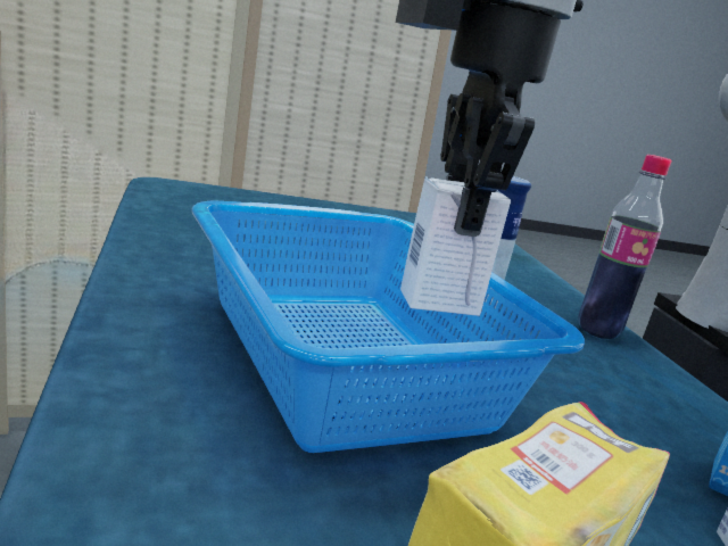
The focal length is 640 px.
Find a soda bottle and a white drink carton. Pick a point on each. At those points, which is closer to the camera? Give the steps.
Soda bottle: at (610, 289), depth ~ 81.1 cm
White drink carton: at (460, 280), depth ~ 53.6 cm
Depths: 53.6 < 81.1
Answer: white drink carton
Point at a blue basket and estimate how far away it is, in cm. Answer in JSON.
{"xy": [297, 381], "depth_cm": 44.7}
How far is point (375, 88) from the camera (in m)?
1.45
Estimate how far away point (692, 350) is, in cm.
93.8
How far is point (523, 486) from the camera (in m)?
0.33
